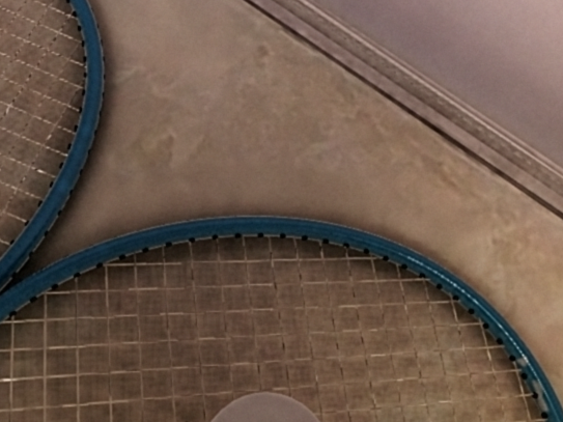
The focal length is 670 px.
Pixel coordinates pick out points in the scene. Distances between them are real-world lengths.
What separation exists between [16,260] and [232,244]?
83 millimetres

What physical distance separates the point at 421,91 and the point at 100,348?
0.22 m

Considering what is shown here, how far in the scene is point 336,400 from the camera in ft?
0.84

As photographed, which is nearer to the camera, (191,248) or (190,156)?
(191,248)

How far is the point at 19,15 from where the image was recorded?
0.930ft

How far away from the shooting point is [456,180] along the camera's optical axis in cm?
31.2

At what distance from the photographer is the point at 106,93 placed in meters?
0.28

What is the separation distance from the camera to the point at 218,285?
252 mm

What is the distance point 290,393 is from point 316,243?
6.5 cm

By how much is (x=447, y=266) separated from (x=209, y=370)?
0.368 feet

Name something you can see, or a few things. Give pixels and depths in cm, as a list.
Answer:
- blue badminton racket (18, 255): 23.5 cm

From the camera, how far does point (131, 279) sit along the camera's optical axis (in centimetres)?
25.4

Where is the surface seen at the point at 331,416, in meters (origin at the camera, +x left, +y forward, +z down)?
(-0.018, 0.252, 0.076)

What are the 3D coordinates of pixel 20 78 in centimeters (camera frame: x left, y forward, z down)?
(10.9, 27.7, -5.6)

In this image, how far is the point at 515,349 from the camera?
27.4 centimetres

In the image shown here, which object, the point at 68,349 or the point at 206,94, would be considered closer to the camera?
the point at 68,349

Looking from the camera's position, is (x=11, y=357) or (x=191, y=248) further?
(x=191, y=248)

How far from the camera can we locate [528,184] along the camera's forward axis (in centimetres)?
34.4
